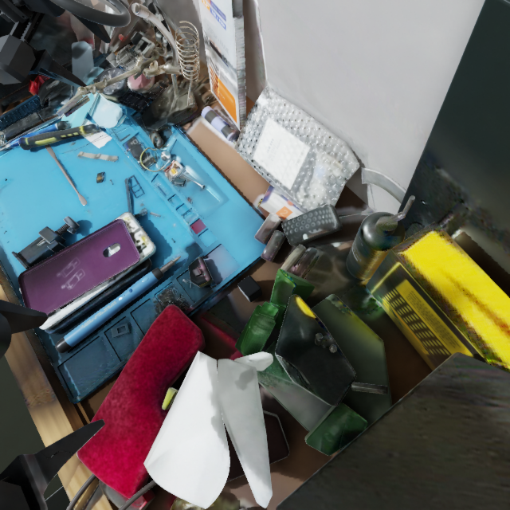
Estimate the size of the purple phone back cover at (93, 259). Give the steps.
Physical size ≈ 14.8 cm
Edges: (23, 300), (132, 238)
Size in pixels = √((132 - 23)² + (300 - 238)²) = 125 px
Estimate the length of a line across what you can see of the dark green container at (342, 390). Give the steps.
Physical size ≈ 11.0 cm
Edges: (270, 393), (359, 317)
Size in pixels = √((359 - 270)² + (393 - 317)²) = 117 px
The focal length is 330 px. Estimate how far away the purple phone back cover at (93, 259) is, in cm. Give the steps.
Depth = focal length · physical size / size in pixels = 330 · 14.8 / 125 = 39.1 cm
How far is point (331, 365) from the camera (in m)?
0.265
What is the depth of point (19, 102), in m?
0.551
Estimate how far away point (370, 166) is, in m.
0.336
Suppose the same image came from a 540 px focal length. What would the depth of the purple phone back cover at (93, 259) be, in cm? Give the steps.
Depth = focal length · physical size / size in pixels = 540 · 14.8 / 125 = 63.9 cm
